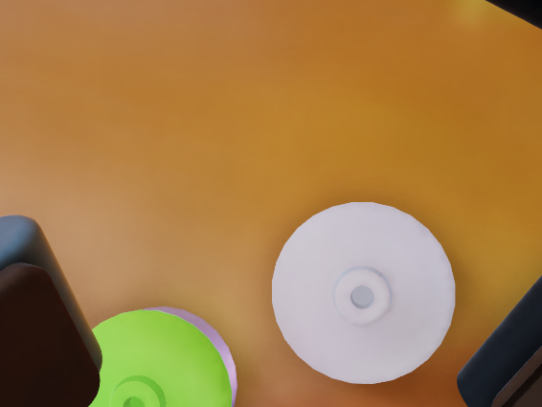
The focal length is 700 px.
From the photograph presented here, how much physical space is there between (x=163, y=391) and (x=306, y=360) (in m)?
0.020

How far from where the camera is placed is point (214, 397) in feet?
0.312

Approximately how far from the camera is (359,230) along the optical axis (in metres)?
0.093

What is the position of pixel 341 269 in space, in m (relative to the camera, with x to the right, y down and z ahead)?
(0.009, 0.009, 0.092)

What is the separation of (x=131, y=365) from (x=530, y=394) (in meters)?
0.051

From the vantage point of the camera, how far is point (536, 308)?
81mm

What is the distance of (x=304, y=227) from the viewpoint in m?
0.095

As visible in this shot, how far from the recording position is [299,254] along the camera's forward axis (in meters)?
0.094

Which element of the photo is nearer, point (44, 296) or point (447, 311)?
point (44, 296)

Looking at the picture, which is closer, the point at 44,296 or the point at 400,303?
the point at 44,296

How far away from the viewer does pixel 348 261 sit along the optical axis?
9.2cm

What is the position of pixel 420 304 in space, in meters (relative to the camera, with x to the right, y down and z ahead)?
(0.020, 0.013, 0.091)

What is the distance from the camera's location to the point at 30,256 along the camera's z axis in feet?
0.240

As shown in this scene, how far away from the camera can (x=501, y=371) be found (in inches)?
3.29
